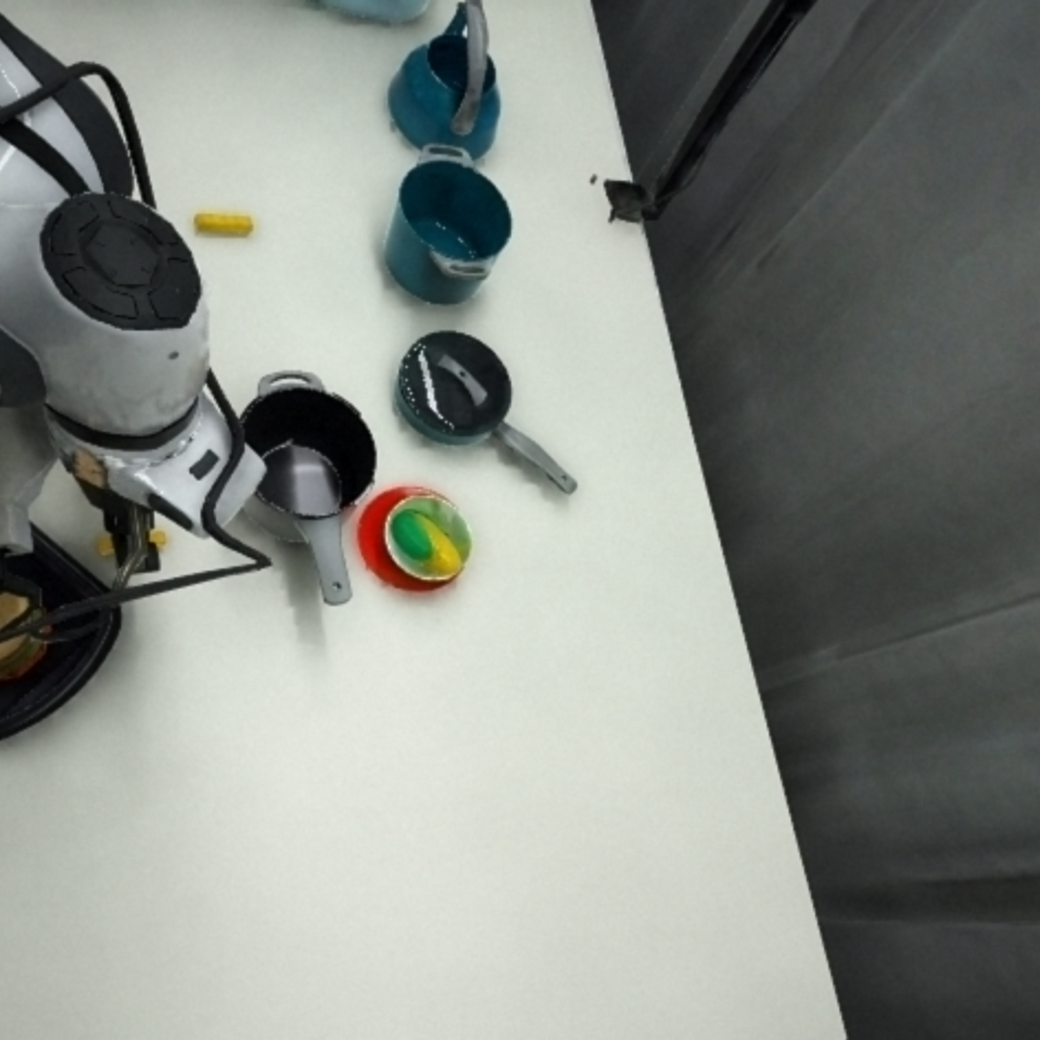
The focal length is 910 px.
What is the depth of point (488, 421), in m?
0.881
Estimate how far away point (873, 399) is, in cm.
97.8
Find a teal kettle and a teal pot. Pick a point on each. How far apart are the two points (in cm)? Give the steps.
Teal kettle: pixel (455, 80), depth ~ 102.0 cm
Teal pot: pixel (470, 219), depth ~ 94.7 cm
Difference across the image ~ 19.0 cm
Depth difference = 102.0 - 94.7 = 7.3 cm
Straight-line distance = sqrt(difference across the image**2 + depth difference**2) = sqrt(19.0**2 + 7.3**2) = 20.4 cm
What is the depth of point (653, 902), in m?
0.846
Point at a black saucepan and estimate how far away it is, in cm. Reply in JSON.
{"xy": [309, 477], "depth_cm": 83.0}
